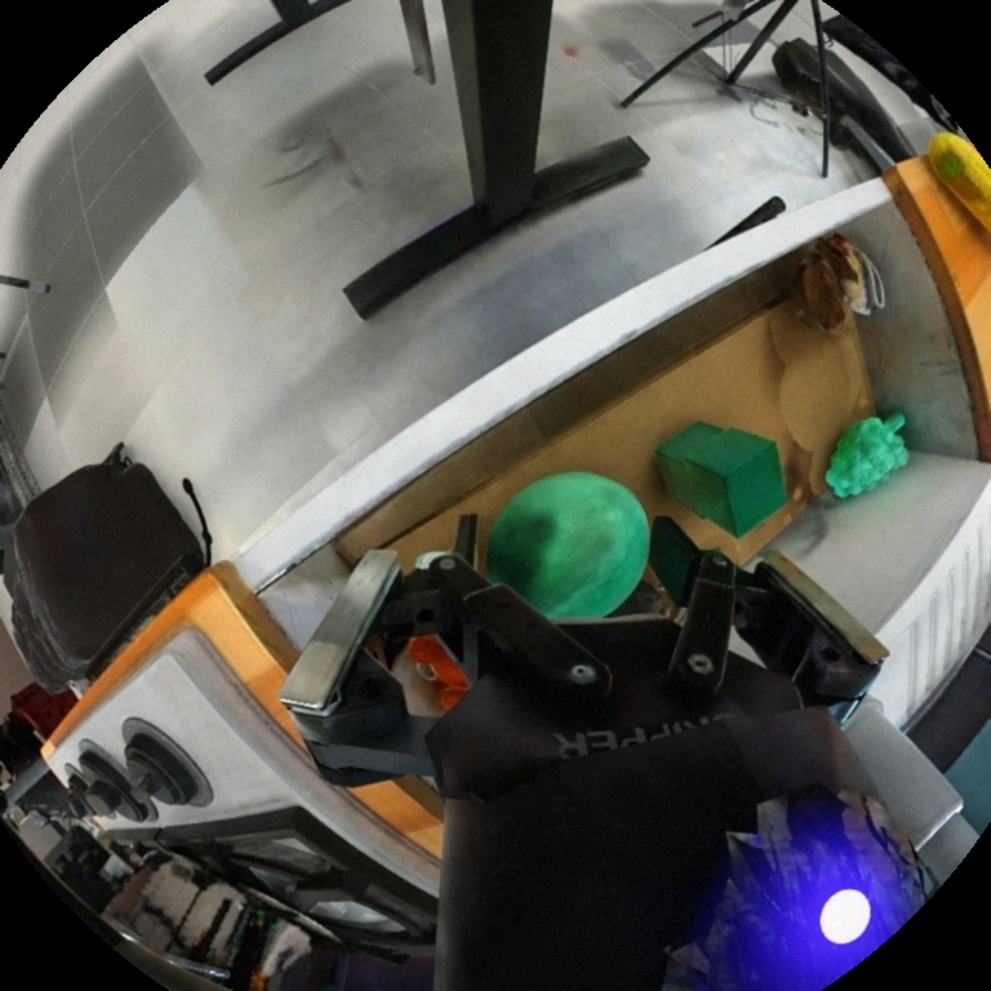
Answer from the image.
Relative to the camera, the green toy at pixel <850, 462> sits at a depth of 178mm.
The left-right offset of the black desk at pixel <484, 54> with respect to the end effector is 40mm left.
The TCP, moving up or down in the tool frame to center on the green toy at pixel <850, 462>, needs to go 27mm up.
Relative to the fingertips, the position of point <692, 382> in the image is higher.
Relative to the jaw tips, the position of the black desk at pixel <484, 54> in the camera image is higher.
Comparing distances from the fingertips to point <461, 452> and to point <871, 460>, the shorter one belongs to point <461, 452>.
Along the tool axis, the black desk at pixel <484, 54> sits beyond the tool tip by 181mm.
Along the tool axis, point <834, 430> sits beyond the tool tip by 45mm.
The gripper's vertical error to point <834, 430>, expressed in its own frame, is 41mm up.
